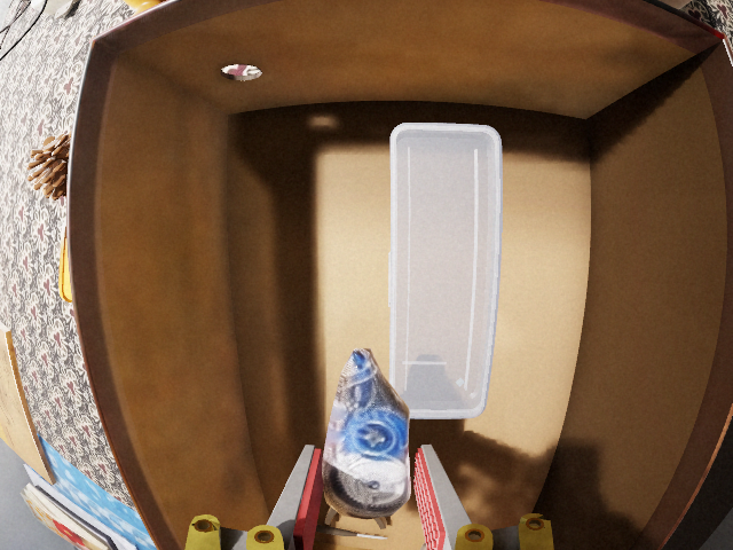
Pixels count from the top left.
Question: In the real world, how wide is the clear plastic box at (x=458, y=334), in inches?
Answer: 2.0 inches.

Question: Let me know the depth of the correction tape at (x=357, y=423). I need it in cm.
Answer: 12.5 centimeters.

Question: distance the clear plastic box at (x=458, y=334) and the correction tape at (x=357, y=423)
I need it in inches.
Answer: 2.4 inches.

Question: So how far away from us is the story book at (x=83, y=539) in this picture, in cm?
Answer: 28.2 centimeters.

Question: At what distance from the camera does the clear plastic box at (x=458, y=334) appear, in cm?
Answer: 15.0 centimeters.

